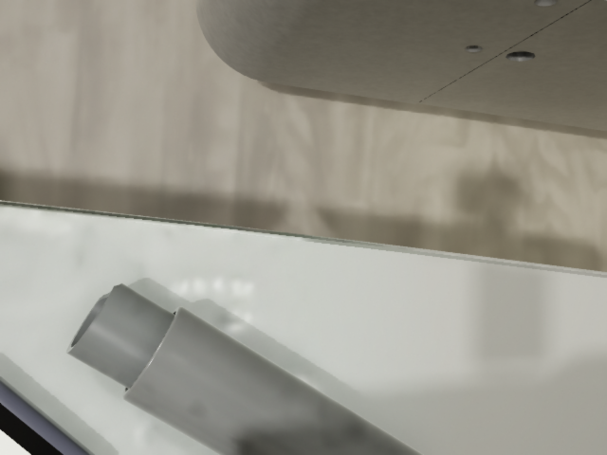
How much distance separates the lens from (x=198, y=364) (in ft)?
0.518

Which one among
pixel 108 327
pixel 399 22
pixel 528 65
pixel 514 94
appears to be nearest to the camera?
pixel 108 327

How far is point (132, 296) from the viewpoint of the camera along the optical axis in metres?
0.164

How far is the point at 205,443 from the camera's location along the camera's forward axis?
0.163 meters

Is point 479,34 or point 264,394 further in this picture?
point 479,34

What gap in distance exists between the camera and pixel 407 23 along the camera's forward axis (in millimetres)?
323

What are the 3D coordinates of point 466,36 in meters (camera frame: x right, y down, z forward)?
(0.079, -0.093, 0.334)

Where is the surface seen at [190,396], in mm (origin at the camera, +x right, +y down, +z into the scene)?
(-26, 39, 157)

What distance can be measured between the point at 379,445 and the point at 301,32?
0.234m

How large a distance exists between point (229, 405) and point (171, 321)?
0.025 m

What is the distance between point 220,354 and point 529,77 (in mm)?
293

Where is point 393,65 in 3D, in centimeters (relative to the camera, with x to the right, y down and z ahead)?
(5.0, -9.1, 38.6)

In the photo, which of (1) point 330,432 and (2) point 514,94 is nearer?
(1) point 330,432

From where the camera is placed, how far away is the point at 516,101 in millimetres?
438

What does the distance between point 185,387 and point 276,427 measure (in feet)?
0.077

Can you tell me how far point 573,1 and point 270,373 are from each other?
214mm

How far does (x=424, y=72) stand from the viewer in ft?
1.291

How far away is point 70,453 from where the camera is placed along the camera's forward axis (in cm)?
16.4

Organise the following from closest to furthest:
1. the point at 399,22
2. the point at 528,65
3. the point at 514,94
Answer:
the point at 399,22 → the point at 528,65 → the point at 514,94

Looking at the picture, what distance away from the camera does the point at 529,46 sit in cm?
34.1

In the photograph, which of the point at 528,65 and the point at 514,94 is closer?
the point at 528,65

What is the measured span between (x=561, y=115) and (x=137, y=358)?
383mm

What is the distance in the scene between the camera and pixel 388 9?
1.016ft
